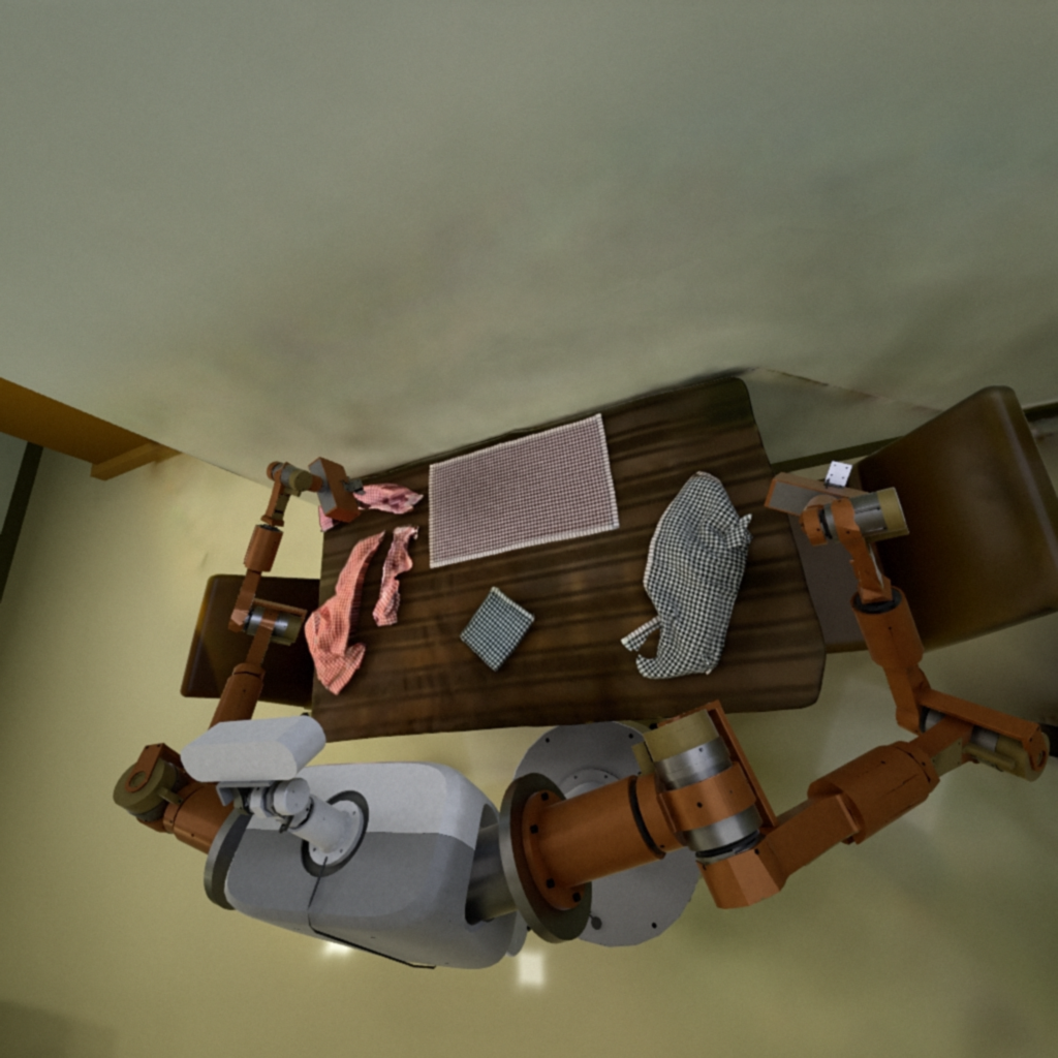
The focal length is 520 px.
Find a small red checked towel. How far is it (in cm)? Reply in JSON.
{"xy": [397, 552], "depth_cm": 141.9}
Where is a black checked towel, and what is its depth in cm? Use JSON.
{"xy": [705, 516], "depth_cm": 109.1}
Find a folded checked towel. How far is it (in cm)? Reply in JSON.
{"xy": [487, 626], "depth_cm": 124.2}
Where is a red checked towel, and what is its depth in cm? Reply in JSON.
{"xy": [325, 624], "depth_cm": 141.7}
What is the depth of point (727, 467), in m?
1.133
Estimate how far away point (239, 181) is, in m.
0.727
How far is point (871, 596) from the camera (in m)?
0.632
